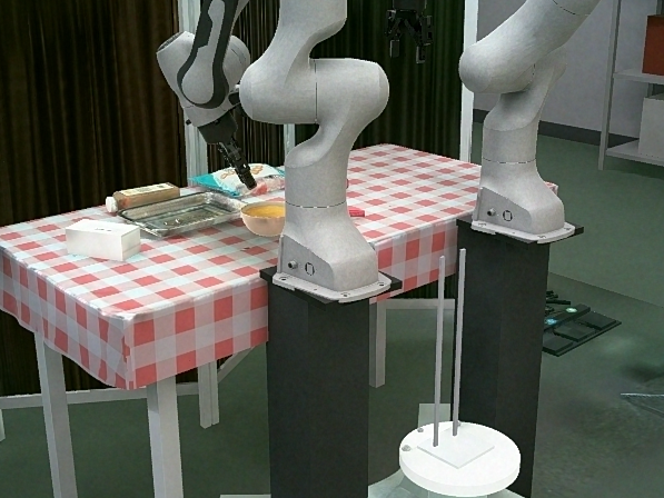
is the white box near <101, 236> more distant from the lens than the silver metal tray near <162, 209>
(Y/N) N.
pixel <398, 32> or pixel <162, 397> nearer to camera pixel <162, 397>
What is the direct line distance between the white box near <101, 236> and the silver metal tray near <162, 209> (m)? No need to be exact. 0.3
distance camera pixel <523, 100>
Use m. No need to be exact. 1.9
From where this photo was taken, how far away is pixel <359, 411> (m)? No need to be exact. 1.8
